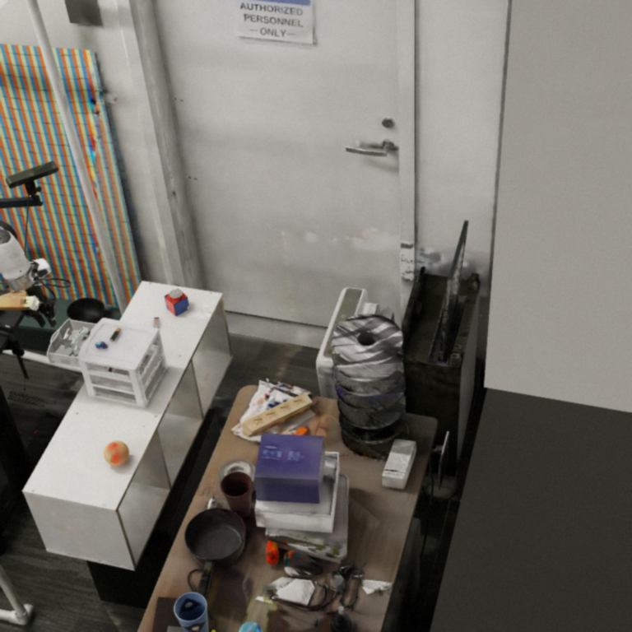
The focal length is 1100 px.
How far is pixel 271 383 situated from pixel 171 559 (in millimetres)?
682

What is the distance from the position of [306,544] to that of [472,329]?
4.166 feet

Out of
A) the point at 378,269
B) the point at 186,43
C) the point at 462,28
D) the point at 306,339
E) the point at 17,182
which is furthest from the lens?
the point at 306,339

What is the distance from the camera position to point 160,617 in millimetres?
2938

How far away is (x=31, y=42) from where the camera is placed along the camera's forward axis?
3.897 m

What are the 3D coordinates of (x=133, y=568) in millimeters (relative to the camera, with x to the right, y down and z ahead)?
(-550, 761, 3329)

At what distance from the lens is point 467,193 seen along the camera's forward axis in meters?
3.820

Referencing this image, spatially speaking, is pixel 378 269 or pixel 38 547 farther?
pixel 378 269

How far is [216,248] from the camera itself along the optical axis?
4.547 metres

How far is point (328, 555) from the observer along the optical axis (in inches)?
117.51

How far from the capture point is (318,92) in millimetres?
3853

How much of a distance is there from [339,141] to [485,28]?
79.2cm

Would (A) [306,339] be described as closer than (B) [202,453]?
No

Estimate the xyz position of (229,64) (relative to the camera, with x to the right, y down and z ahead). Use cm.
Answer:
(-30.5, -88.3, 387.8)

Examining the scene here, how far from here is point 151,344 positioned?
3341mm

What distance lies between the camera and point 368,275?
440.7 cm

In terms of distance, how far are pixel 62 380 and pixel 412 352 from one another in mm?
1646
